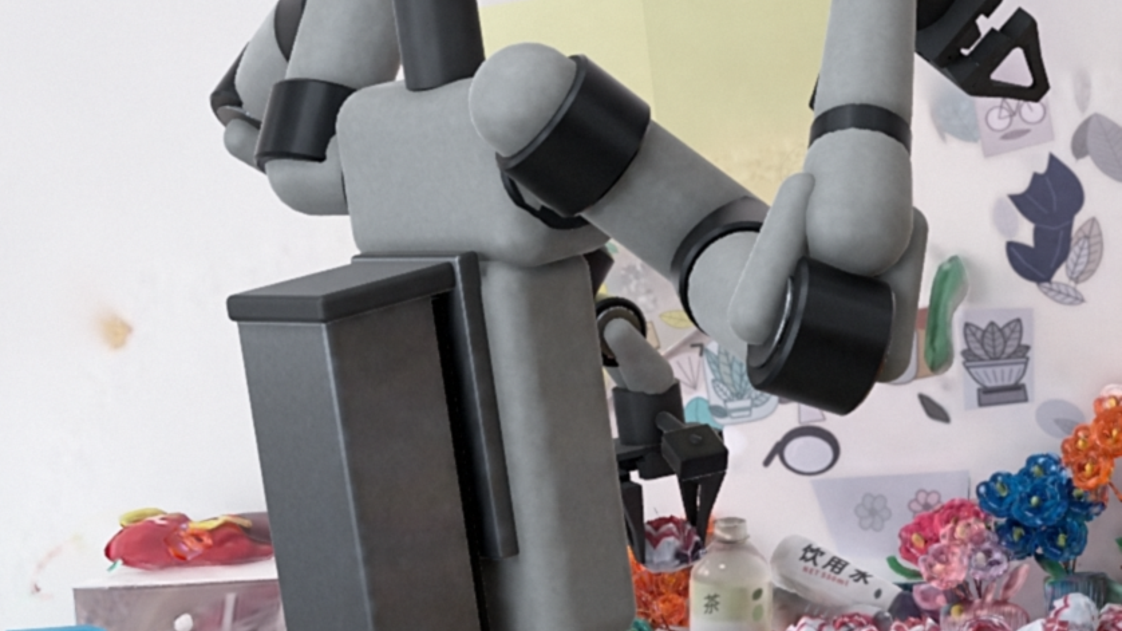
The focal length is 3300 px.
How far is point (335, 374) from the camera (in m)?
2.241
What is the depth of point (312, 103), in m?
2.441
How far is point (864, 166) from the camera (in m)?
2.013
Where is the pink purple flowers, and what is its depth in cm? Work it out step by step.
Pixel: (971, 541)
Endpoints: (922, 574), (1026, 574)
Size in pixels = 1026 - 922 = 104 px
Actual size: about 8.5 cm
Distance from the camera = focal length * actual size / size in pixels = 3300 * 8.5 / 104 = 269.7 cm
